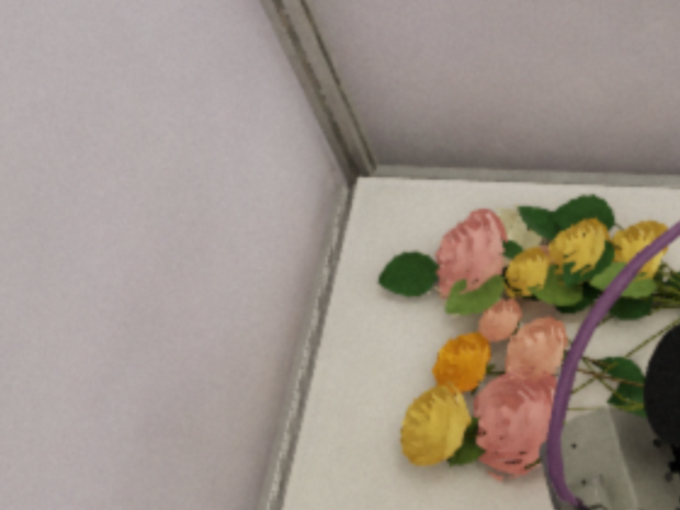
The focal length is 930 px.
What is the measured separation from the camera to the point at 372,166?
1.013 m

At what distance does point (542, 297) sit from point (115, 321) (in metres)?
0.352

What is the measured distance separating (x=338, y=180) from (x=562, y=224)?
0.865 feet

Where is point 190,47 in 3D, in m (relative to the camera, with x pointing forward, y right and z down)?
(0.703, -0.100, -0.144)

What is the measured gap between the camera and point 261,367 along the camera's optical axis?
829 millimetres

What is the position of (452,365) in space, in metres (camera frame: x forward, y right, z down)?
(0.784, 0.097, 0.095)

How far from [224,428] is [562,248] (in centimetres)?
32.5

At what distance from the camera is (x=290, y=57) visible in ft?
2.799

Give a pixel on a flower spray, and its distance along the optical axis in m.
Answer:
(537, 229), 0.825 m

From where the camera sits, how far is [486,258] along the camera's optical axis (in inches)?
31.99

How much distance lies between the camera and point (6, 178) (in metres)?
0.530

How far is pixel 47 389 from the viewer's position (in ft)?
1.847

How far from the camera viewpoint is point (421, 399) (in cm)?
75.4

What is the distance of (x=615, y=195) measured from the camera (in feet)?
2.835
